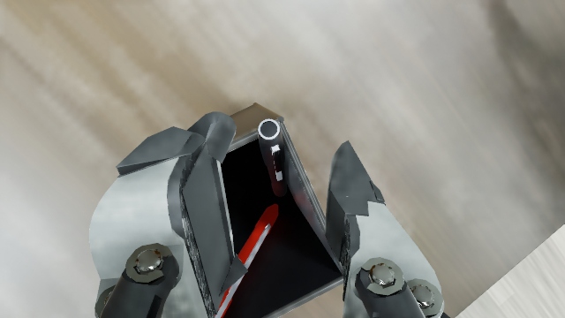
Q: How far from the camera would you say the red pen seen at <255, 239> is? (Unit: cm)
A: 25.1 cm
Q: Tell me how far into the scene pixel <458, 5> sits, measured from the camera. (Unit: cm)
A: 29.7 cm
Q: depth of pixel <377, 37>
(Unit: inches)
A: 11.5 in
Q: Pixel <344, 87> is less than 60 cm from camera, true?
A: yes
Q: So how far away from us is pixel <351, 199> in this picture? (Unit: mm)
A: 108 mm
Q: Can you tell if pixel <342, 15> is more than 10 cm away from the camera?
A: yes
